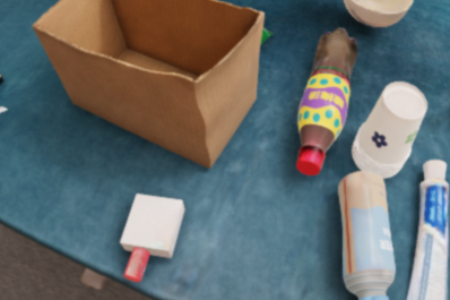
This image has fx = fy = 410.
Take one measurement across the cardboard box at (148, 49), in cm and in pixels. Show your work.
True span ≈ 29.6 cm
Endpoints: (54, 5), (255, 99)
Span in the image = √((255 − 54)² + (99 − 5)²) = 222 px
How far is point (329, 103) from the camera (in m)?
0.483
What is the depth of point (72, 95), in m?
0.575
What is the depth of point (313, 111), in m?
0.483
